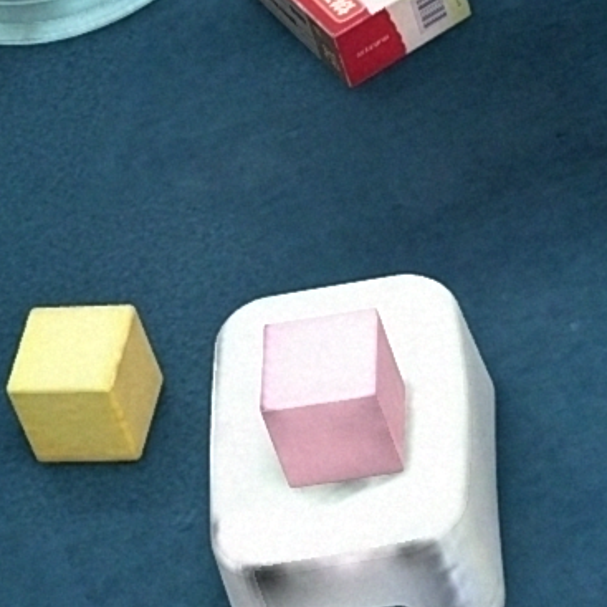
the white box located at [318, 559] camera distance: 2.33 metres
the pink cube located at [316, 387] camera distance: 2.32 metres
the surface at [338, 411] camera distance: 2.32 metres
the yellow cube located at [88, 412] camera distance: 2.52 metres
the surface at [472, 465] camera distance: 2.37 metres
